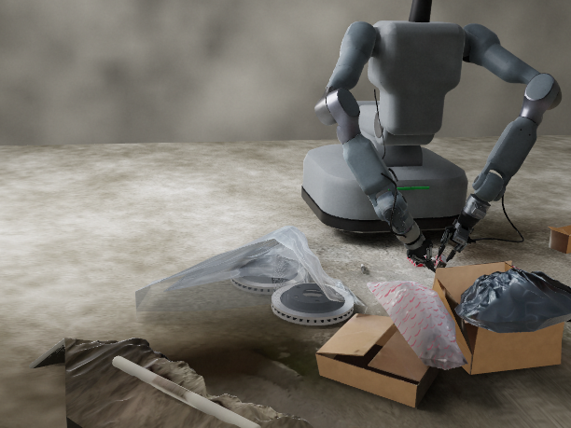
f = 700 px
- The spot at pixel (490, 56) farther than the large clear bag seen at (292, 277) by, in m? A rough figure will do.
= 0.4
- The white red printed plastic bag seen at (415, 313) vs the spot at pixel (90, 214): is the first one nearer the camera?
= yes
- Tell which is farther away: the spot at pixel (353, 31) or the brown cardboard box seen at (368, 367).
= spot at pixel (353, 31)
- what is distance of the black plastic bag seen at (517, 293) to the camera
(Unit: m) A rough figure will do.
= 1.7
